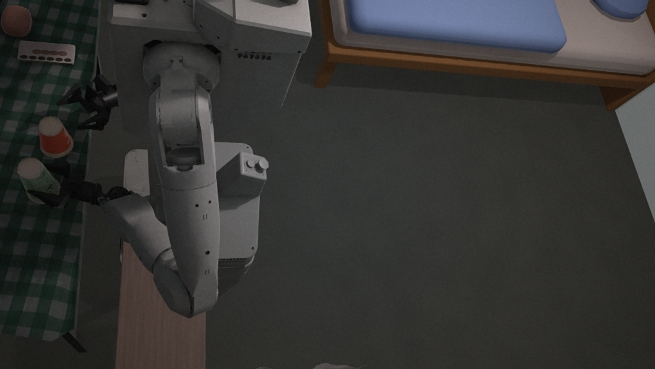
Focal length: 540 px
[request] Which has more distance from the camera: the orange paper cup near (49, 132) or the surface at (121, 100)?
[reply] The orange paper cup near (49, 132).
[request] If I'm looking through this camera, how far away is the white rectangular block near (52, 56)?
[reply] 5.5 feet.
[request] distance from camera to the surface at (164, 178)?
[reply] 3.6 feet.
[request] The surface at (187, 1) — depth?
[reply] 3.5 feet.
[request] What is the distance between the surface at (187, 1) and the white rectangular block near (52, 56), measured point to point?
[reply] 2.8 feet.
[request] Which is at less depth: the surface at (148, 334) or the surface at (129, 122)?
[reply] The surface at (129, 122).
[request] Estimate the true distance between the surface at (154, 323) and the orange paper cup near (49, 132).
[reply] 2.1 feet.
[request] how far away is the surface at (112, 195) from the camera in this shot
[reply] 4.9 feet.
